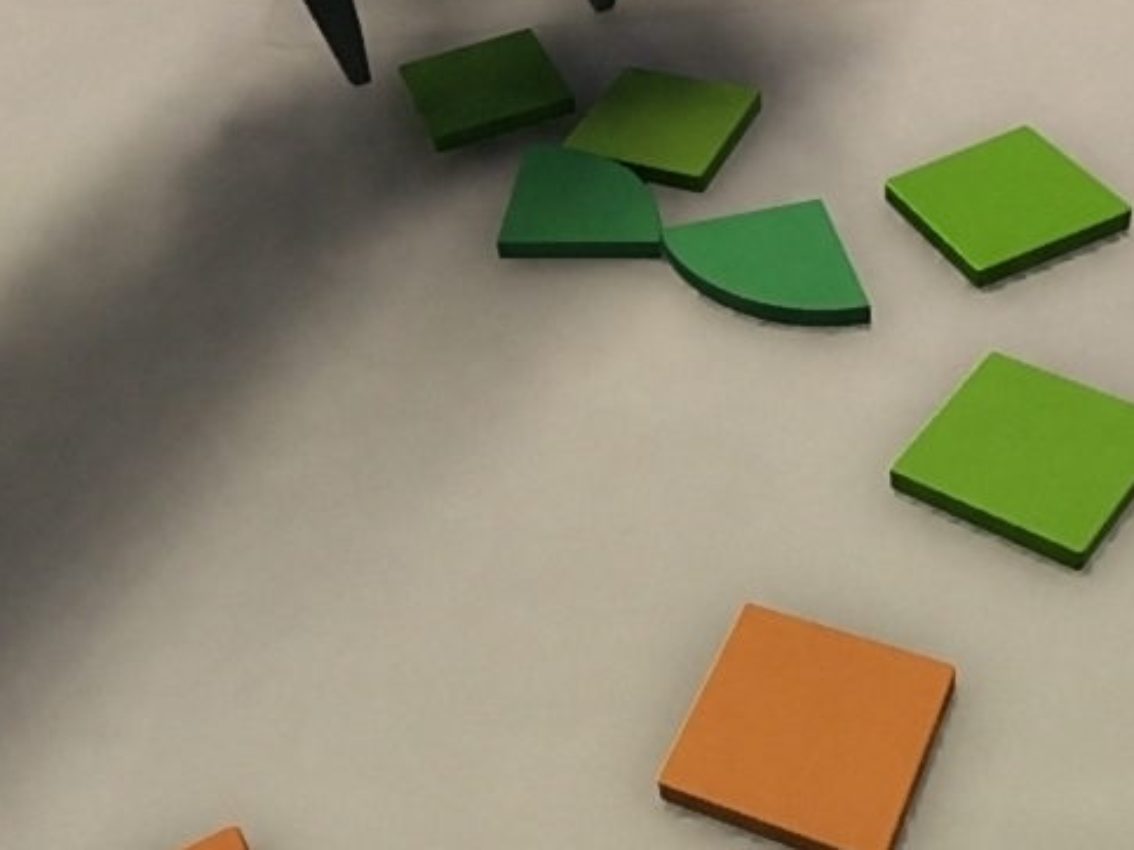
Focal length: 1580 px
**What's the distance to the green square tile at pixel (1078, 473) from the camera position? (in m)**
0.194 metres

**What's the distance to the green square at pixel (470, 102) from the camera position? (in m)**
0.279 metres

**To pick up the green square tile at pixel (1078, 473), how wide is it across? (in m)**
0.026 metres

